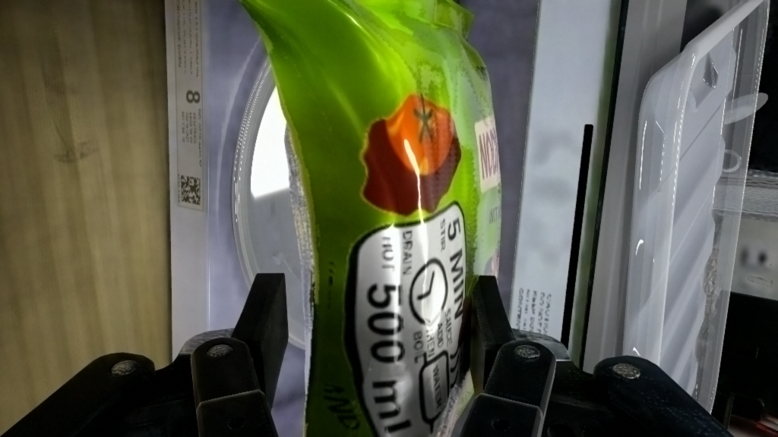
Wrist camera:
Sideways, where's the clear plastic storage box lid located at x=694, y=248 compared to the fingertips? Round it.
right: 7 inches

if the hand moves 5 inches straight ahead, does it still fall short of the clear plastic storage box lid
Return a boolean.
true

